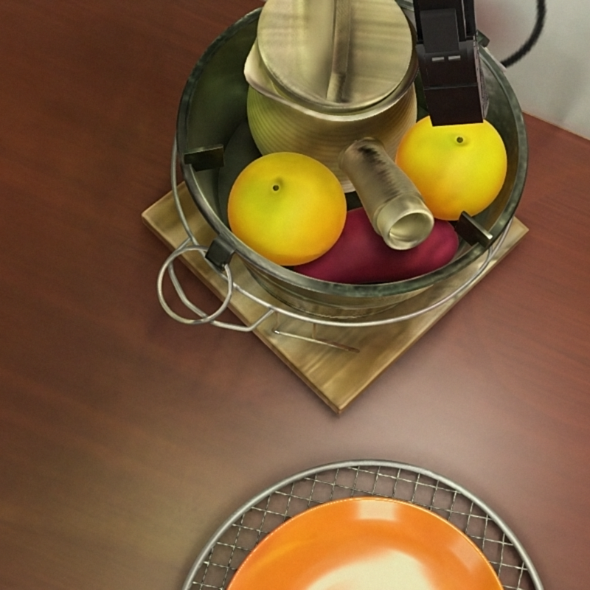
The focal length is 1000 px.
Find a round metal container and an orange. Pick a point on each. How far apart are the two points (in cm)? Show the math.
Round metal container: pixel (226, 151), depth ~ 71.7 cm
Orange: pixel (262, 215), depth ~ 60.6 cm
Offset in the image plane ~ 7.1 cm
Depth offset = 71.7 - 60.6 = 11.1 cm
Straight-line distance = sqrt(offset in the image plane**2 + depth offset**2) = sqrt(7.1**2 + 11.1**2) = 13.2 cm
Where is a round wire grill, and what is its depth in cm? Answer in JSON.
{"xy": [233, 519], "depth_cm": 69.1}
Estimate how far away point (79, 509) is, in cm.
68.7
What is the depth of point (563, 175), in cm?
85.4
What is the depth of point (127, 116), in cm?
80.7
